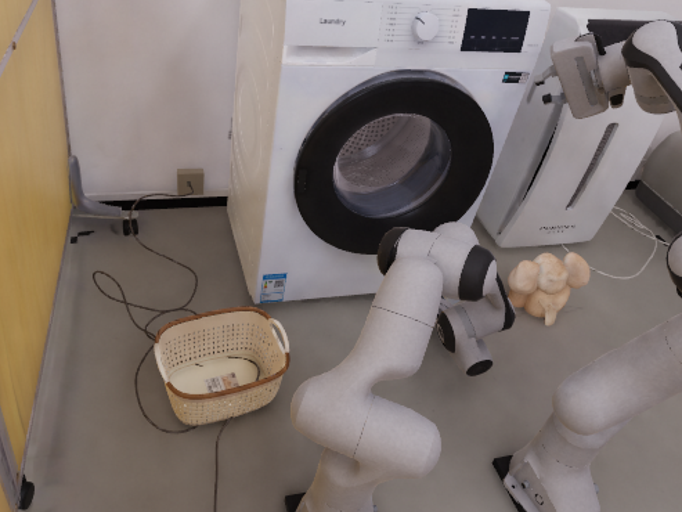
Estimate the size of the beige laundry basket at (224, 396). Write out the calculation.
Physical span ≈ 29.2 cm
Opposite edges: (163, 378), (288, 347)
Span in the image = √((288 - 163)² + (378 - 347)²) = 129 px
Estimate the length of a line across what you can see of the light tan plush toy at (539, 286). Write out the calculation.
Physical span ≈ 21.1 cm
Opposite edges: (523, 306), (569, 253)
Span in the image = √((569 - 523)² + (306 - 253)²) = 70 px
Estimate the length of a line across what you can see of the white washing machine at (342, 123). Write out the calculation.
Physical span ≈ 71.9 cm
Opposite edges: (232, 117), (507, 133)
Span in the image = √((507 - 232)² + (133 - 117)²) = 275 px
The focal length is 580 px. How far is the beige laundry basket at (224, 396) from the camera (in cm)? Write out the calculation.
Distance = focal length · physical span / span in the image = 580 · 29.2 / 129 = 131.3 cm
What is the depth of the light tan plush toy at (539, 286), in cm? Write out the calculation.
Distance = focal length · physical span / span in the image = 580 · 21.1 / 70 = 174.8 cm
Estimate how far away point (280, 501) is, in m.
1.219
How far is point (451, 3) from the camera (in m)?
1.193
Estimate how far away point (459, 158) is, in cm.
137.9
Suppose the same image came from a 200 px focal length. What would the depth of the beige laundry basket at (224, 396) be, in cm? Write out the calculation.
Distance = focal length · physical span / span in the image = 200 · 29.2 / 129 = 45.3 cm
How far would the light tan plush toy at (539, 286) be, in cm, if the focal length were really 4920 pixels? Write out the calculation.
Distance = focal length · physical span / span in the image = 4920 · 21.1 / 70 = 1483.0 cm
